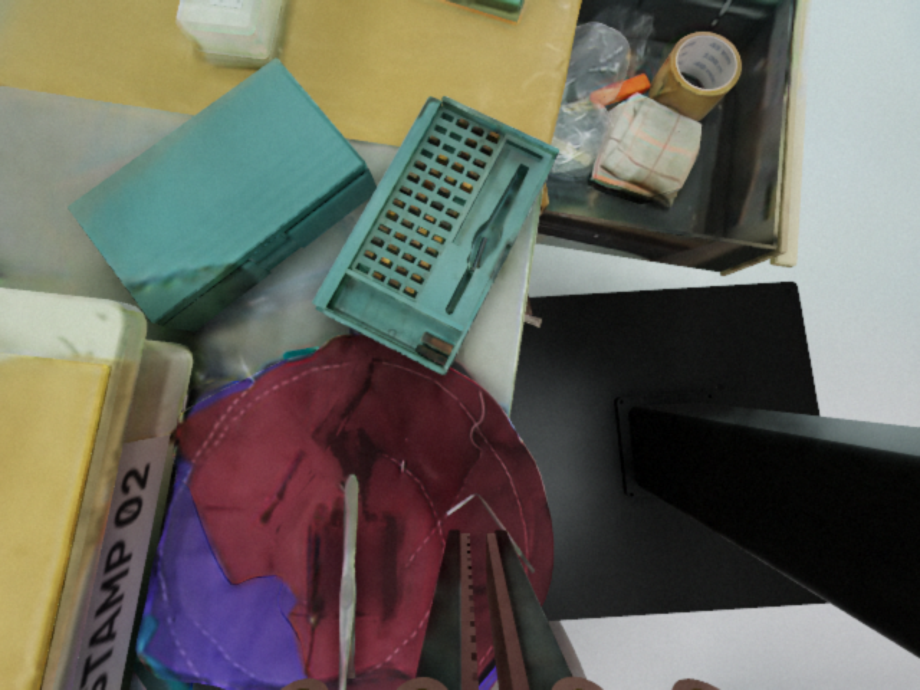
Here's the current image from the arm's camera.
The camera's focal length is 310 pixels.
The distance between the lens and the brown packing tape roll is 16 in.
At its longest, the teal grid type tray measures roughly 5 in.
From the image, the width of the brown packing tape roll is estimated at 3 in.
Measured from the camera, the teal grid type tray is 6 in away.
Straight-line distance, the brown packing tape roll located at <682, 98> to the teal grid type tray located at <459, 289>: 20 in.
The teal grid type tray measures 3 in across.
